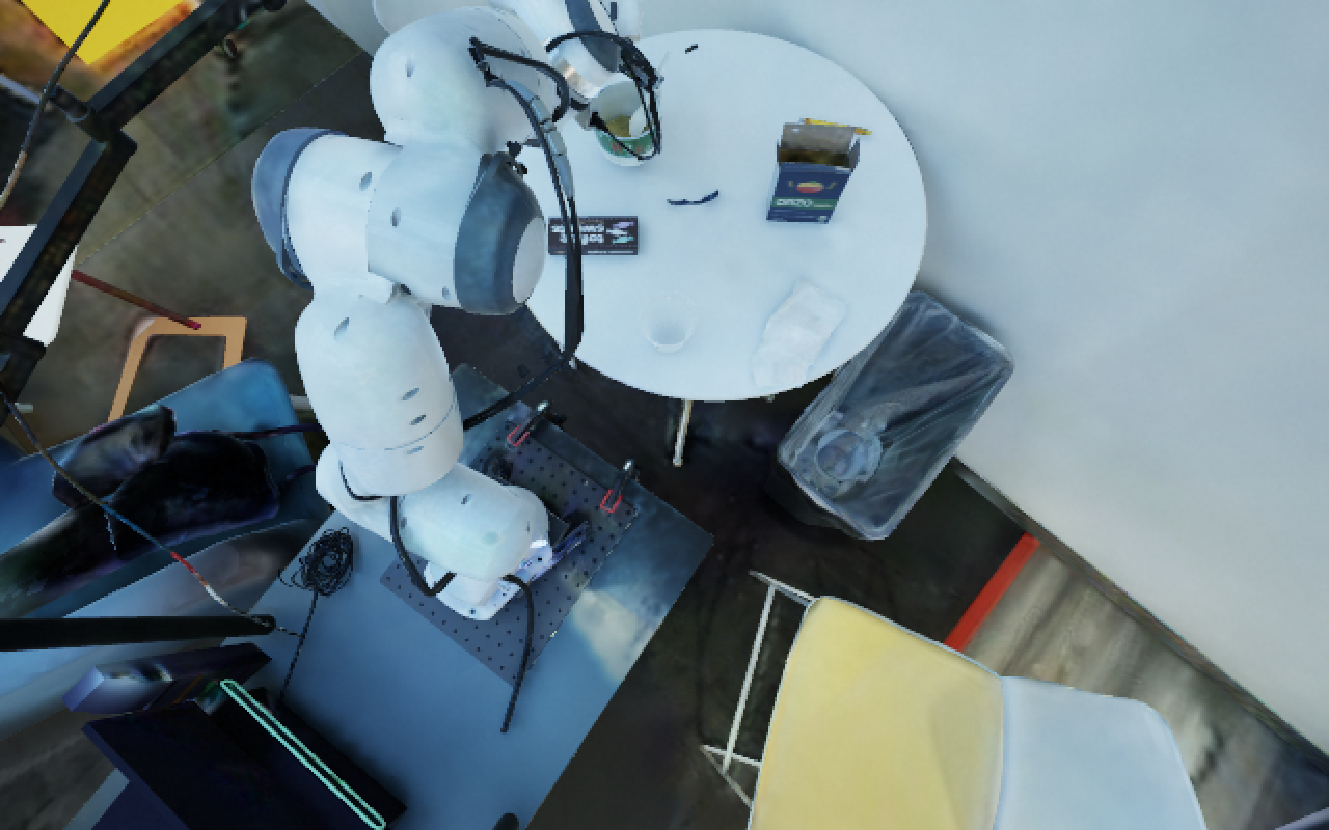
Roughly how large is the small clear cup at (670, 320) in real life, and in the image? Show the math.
Physical size ≈ 10.2 cm
Edge pixels: (646, 297), (689, 339)
Apparent size = √((689 - 646)² + (339 - 297)²) = 60 px
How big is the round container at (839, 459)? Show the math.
Physical size ≈ 16.2 cm
Edge pixels: (816, 455), (870, 455)
Apparent size = 870 - 816 = 54 px
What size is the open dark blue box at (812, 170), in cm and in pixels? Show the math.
Physical size ≈ 16.4 cm
Edge pixels: (810, 221), (815, 124)
Apparent size = √((815 - 810)² + (221 - 124)²) = 97 px
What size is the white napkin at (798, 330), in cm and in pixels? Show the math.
Physical size ≈ 19.3 cm
Edge pixels: (764, 385), (823, 290)
Apparent size = √((823 - 764)² + (385 - 290)²) = 112 px
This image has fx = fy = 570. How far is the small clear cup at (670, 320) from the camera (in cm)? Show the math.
Distance = focal length × physical size / apparent size = 570 × 10.2 / 60 = 96.9 cm
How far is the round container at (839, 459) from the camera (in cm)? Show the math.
Distance = focal length × physical size / apparent size = 570 × 16.2 / 54 = 171.0 cm
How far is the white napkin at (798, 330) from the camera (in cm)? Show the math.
Distance = focal length × physical size / apparent size = 570 × 19.3 / 112 = 98.2 cm
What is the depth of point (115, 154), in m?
0.580
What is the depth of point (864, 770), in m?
1.031
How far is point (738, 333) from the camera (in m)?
0.937
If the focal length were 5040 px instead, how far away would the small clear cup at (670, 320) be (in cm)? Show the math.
Distance = focal length × physical size / apparent size = 5040 × 10.2 / 60 = 856.8 cm
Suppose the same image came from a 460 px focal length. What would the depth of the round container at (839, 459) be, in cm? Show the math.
Distance = focal length × physical size / apparent size = 460 × 16.2 / 54 = 138.0 cm
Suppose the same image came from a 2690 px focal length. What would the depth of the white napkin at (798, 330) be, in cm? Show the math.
Distance = focal length × physical size / apparent size = 2690 × 19.3 / 112 = 463.5 cm
